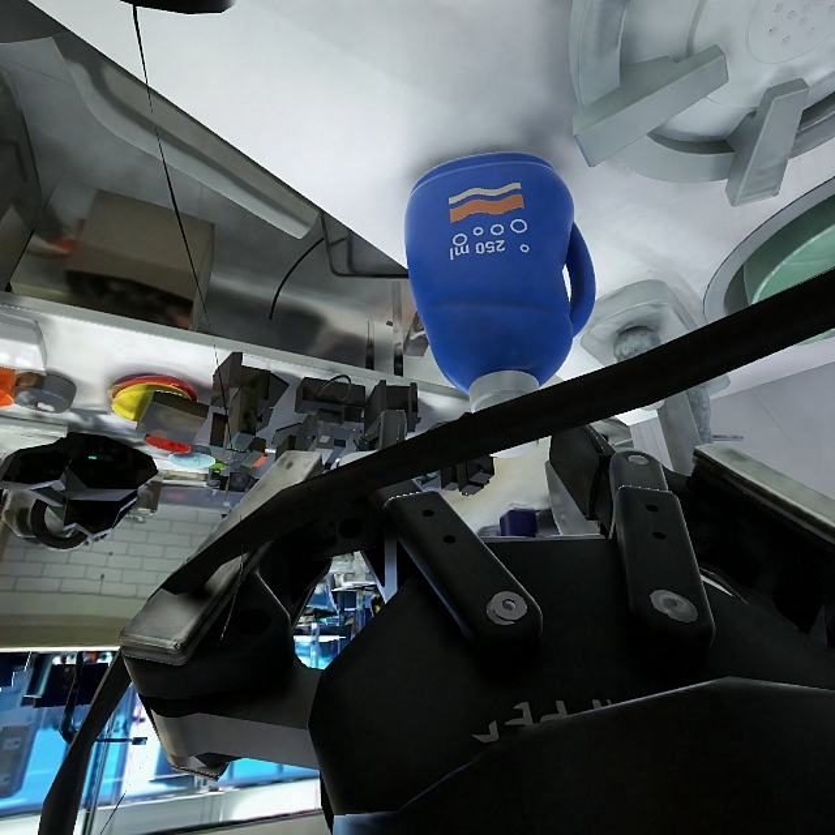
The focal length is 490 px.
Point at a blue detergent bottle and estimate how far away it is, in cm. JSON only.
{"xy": [497, 285], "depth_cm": 17.1}
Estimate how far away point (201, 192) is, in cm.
121.2
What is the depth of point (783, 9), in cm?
14.7
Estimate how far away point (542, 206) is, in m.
0.183
